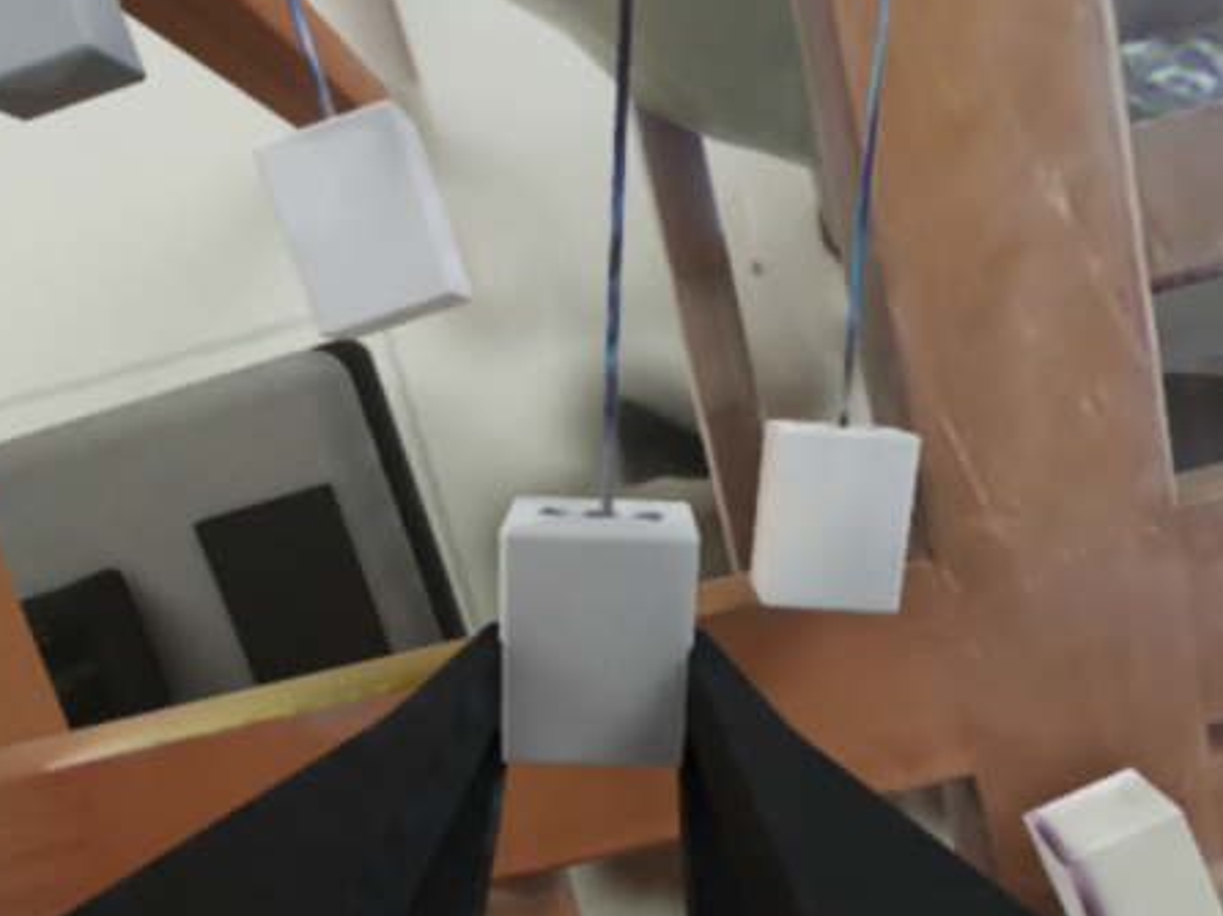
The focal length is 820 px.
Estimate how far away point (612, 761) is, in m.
0.108
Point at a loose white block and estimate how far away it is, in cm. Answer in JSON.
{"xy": [1117, 846], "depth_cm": 15.6}
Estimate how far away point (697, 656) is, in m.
0.100
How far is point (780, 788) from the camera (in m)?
0.068
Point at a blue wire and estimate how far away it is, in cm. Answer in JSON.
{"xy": [612, 410], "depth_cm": 10.6}
